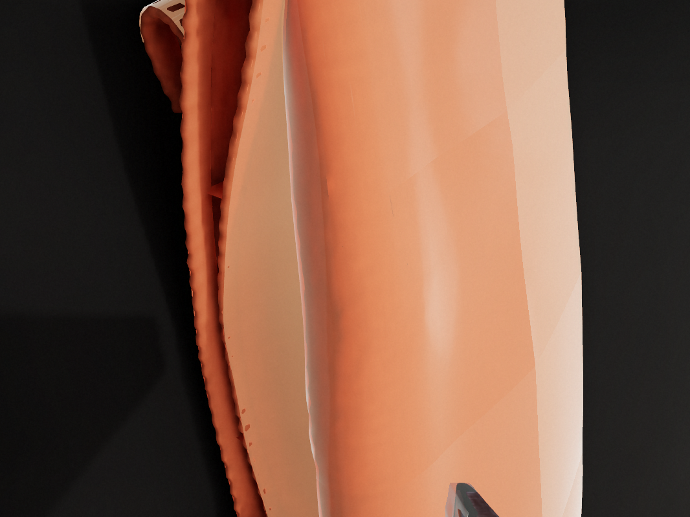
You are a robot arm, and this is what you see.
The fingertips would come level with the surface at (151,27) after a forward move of 4 cm.
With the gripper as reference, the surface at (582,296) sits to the right.
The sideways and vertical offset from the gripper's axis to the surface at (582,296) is 8 cm right and 3 cm down.
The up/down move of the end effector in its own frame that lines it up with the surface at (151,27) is 5 cm up.
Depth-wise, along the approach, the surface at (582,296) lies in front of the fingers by 10 cm.
